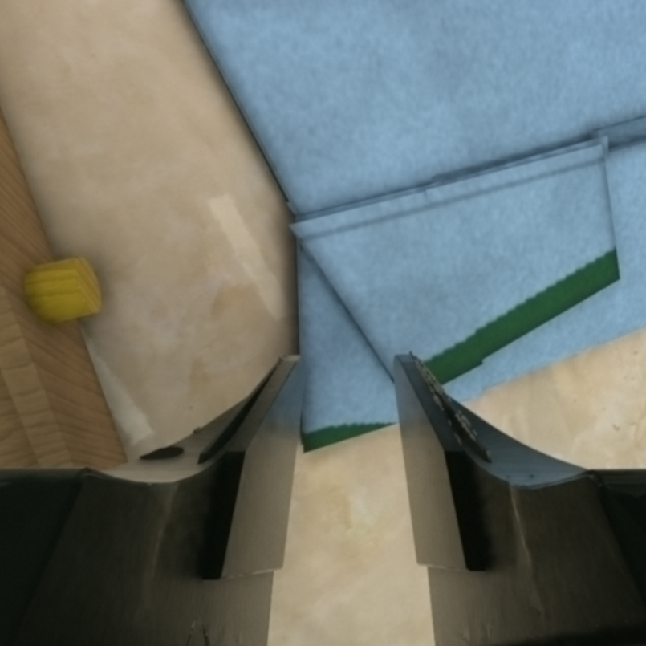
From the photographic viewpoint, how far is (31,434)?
13.0cm

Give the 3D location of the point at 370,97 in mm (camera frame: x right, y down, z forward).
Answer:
(17, -82, 153)

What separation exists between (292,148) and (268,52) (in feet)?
0.104

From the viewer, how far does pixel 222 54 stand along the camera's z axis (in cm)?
14.2

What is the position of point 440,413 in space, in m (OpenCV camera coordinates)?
(0.024, 0.019, 0.091)

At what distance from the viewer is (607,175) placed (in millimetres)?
174

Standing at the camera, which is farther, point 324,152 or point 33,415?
point 324,152

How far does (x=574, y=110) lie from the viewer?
17.0 centimetres

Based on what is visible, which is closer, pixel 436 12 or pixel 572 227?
pixel 436 12

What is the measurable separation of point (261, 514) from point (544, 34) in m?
0.193

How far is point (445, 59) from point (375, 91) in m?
0.030

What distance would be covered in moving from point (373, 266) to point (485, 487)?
0.106 meters

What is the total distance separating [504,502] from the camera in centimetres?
5.5

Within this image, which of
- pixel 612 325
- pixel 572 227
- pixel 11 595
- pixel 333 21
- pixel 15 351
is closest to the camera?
pixel 11 595

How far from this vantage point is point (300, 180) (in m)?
0.156

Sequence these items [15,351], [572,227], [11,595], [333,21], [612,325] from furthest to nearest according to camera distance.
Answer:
1. [612,325]
2. [572,227]
3. [333,21]
4. [15,351]
5. [11,595]

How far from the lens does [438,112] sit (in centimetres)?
15.9

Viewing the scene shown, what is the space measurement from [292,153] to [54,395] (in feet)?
0.347

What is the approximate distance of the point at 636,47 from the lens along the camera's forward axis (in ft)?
0.553

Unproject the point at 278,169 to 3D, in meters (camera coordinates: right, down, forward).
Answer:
(-0.015, -0.054, 0.153)

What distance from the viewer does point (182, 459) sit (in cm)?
7.4

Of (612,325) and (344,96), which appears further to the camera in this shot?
(612,325)
